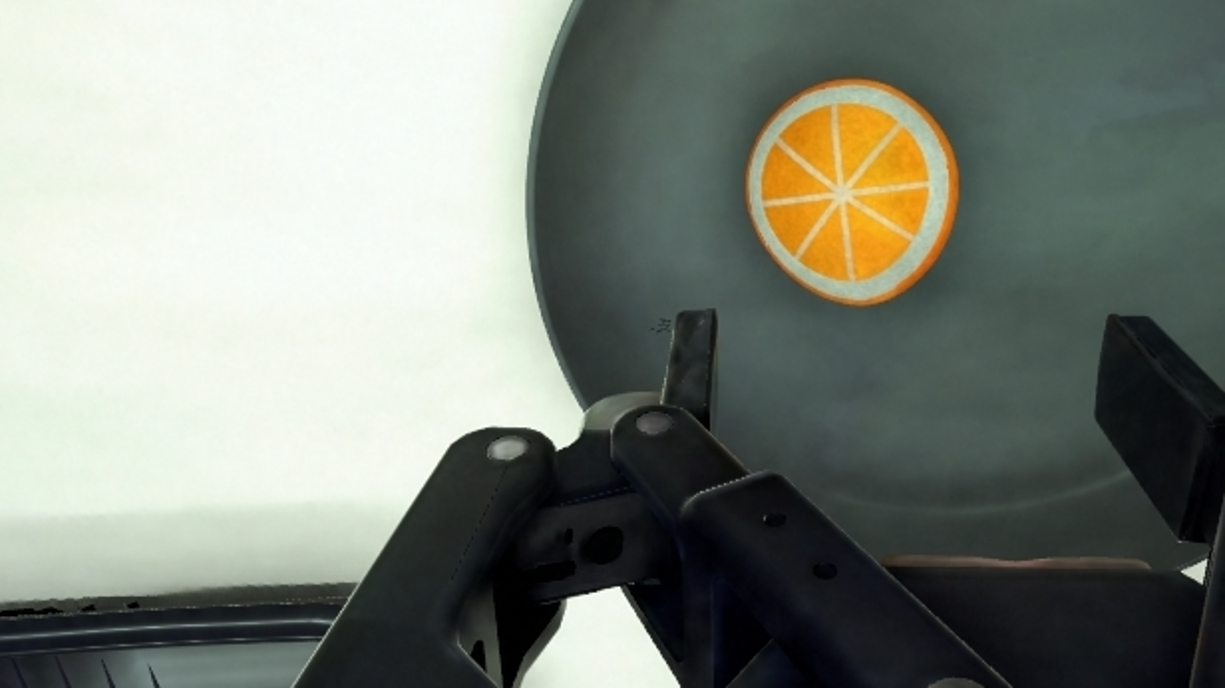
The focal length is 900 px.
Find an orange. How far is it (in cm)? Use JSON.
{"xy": [840, 187], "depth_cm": 22.2}
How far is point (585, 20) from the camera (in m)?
0.22
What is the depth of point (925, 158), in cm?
22.2
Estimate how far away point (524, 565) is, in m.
0.11
